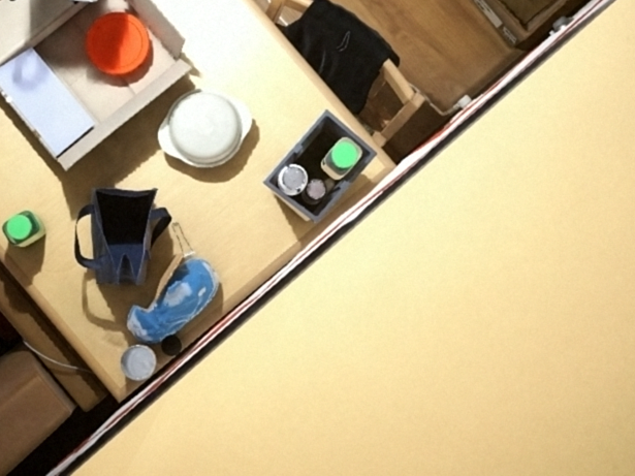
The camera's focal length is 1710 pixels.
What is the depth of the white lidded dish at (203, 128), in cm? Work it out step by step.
Real size ≈ 18.5 cm
Edges: (167, 128), (242, 128)
Apparent size = 242 - 167 = 75 px
Distance from the camera = focal length × real size / apparent size = 1710 × 18.5 / 75 = 421.8 cm
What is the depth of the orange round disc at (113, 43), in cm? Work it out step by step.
Real size ≈ 15.9 cm
Edges: (85, 43), (149, 43)
Apparent size = 149 - 85 = 64 px
Distance from the camera = focal length × real size / apparent size = 1710 × 15.9 / 64 = 424.8 cm
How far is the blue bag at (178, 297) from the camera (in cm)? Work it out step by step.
Real size ≈ 25.1 cm
Edges: (135, 337), (211, 268)
Apparent size = √((211 - 135)² + (337 - 268)²) = 103 px
Distance from the camera = focal length × real size / apparent size = 1710 × 25.1 / 103 = 416.7 cm
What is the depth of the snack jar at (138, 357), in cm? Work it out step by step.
Real size ≈ 8.5 cm
Edges: (138, 345), (138, 380)
Apparent size = 380 - 345 = 35 px
Distance from the camera = focal length × real size / apparent size = 1710 × 8.5 / 35 = 415.3 cm
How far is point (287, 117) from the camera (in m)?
4.324
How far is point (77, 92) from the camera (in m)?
4.320
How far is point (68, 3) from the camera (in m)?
4.254
